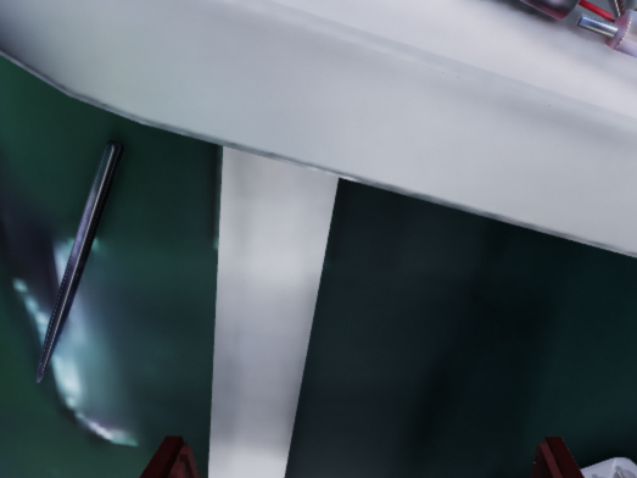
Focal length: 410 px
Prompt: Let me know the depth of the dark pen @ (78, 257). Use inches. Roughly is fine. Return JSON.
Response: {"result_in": 7}

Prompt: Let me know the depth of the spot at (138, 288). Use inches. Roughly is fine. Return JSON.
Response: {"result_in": 7}

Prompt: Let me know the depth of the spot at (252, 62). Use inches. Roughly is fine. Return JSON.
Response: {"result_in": 2}

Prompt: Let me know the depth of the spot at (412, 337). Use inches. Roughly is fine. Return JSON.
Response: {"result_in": 7}

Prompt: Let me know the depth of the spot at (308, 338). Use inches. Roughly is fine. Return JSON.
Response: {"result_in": 7}

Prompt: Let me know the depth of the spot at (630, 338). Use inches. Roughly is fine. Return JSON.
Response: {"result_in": 6}

